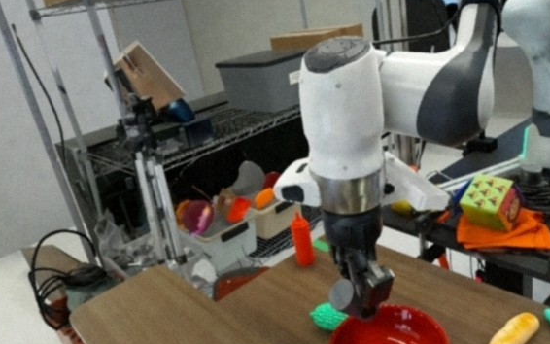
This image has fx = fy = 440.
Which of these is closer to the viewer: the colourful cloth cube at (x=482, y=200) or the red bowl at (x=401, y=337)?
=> the red bowl
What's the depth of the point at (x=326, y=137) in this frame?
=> 447 mm
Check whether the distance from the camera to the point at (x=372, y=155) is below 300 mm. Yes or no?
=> no
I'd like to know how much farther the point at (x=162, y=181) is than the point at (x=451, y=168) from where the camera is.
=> 329 mm
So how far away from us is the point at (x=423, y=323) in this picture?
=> 619 mm
